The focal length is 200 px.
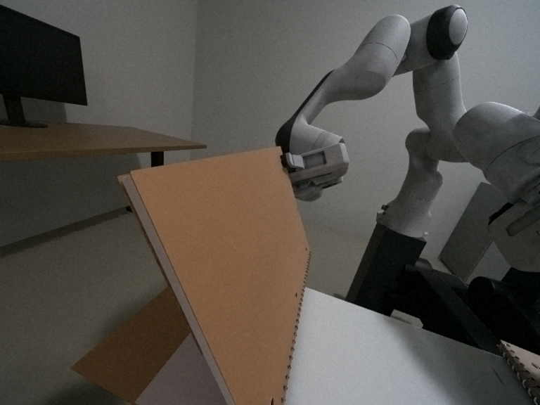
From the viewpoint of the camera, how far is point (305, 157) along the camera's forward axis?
34.5 cm

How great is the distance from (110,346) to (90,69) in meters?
1.914

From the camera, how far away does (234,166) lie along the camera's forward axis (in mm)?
165

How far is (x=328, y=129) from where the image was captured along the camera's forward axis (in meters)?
2.064

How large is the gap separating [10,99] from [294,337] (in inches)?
62.35

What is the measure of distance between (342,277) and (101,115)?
2.192 m

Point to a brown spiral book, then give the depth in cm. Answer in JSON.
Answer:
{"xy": [230, 259], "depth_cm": 13.3}

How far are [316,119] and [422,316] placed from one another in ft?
6.144

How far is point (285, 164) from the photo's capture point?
0.304 m

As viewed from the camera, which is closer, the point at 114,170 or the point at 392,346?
the point at 392,346

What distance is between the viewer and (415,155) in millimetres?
721

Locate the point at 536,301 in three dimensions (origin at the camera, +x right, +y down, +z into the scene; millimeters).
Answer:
(883, 328, 666)

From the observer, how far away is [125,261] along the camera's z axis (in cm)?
126.6

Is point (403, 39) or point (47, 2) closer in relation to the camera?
point (403, 39)

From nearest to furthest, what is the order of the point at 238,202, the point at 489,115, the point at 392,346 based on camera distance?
1. the point at 238,202
2. the point at 392,346
3. the point at 489,115

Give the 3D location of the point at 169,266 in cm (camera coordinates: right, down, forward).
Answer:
(-4.7, 3.0, 9.3)

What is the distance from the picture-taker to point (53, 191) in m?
1.355

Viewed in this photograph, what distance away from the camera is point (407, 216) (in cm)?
73.3
